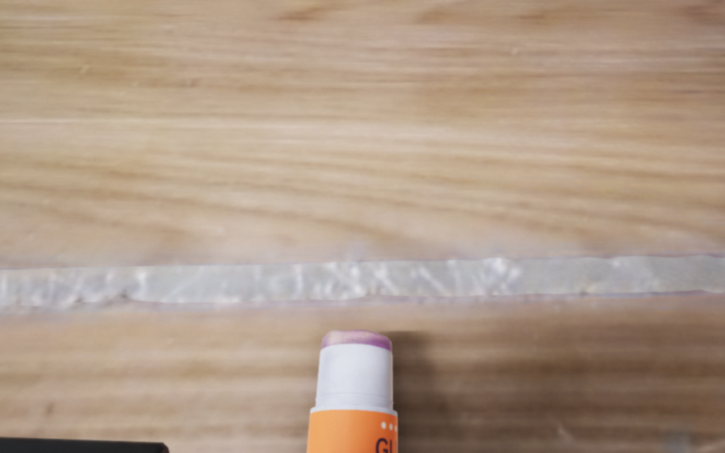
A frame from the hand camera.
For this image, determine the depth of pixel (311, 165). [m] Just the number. 0.242
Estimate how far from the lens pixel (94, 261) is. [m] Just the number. 0.215
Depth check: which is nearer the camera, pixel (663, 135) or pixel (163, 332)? pixel (163, 332)
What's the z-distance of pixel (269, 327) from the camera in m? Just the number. 0.202
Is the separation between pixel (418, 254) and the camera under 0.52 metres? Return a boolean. true
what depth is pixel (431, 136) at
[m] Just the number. 0.252
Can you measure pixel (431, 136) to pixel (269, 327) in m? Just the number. 0.125
